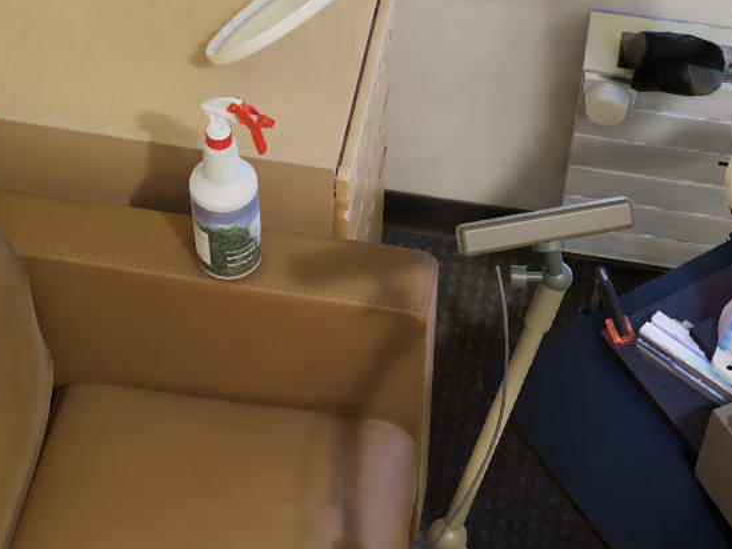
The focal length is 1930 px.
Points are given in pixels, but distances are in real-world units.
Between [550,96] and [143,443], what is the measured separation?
91.9 cm

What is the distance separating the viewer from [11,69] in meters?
2.679

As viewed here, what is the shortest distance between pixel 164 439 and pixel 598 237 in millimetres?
879

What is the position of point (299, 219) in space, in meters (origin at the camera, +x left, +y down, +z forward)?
(0.093, -0.077, 2.679)

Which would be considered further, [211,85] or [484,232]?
[211,85]

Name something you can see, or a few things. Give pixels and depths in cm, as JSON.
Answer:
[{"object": "spray bottle", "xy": [235, 188], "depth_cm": 239.0}, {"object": "knob", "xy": [607, 103], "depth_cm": 286.0}, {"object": "white plate", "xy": [239, 36], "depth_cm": 264.3}]

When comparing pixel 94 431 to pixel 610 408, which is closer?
pixel 610 408

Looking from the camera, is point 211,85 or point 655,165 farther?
point 655,165

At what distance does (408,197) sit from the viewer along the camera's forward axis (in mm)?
3386

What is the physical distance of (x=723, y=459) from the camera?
2190 millimetres

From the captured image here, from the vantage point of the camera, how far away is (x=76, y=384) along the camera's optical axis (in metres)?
2.763

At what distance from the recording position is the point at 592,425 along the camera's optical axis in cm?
234.9

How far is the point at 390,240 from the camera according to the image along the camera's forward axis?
3.447 metres

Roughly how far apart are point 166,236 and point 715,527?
2.663 feet

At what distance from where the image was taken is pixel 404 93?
10.439ft

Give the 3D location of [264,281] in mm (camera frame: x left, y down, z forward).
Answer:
(132, 10, 2517)

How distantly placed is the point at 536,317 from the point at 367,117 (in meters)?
0.813

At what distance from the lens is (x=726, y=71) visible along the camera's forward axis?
9.445ft
